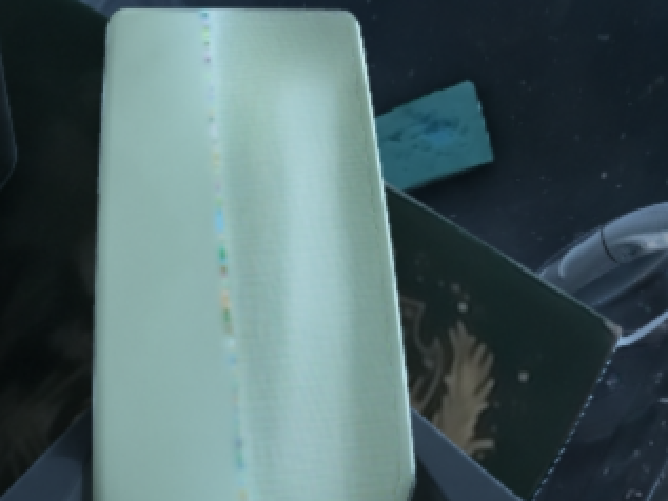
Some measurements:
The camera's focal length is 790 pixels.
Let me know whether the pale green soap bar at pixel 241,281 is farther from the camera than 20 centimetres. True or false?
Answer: False
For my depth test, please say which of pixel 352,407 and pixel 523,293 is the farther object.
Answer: Pixel 523,293
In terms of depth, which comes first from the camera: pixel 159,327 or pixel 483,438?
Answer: Pixel 159,327
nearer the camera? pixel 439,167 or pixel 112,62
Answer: Pixel 112,62
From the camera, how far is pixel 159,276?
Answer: 9.2 centimetres
